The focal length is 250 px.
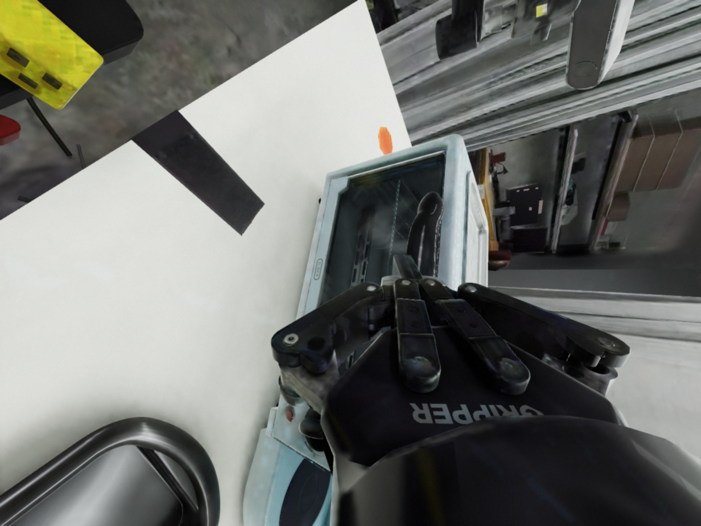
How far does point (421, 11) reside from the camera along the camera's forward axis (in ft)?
4.180

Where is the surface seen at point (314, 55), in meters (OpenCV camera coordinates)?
(-0.054, -0.309, 0.367)

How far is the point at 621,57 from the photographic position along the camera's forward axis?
116.8 centimetres

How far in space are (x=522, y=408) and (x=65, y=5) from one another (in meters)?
0.331

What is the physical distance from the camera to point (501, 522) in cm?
3.0

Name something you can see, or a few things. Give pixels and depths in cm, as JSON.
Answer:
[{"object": "grey ridged tray", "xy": [478, 235], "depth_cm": 35.2}]

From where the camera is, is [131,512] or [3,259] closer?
[3,259]

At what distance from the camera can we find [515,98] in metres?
1.392

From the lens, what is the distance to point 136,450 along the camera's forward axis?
18.9cm

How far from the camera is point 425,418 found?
0.210ft

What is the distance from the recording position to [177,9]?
89.8 cm

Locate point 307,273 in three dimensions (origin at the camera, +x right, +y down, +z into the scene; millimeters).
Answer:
(-52, 12, 298)

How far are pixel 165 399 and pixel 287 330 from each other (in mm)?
197

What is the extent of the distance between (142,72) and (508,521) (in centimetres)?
124.1

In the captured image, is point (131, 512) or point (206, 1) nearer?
point (131, 512)

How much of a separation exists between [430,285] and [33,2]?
24.3 cm

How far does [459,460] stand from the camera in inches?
1.42

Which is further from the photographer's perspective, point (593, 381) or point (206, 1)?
point (206, 1)
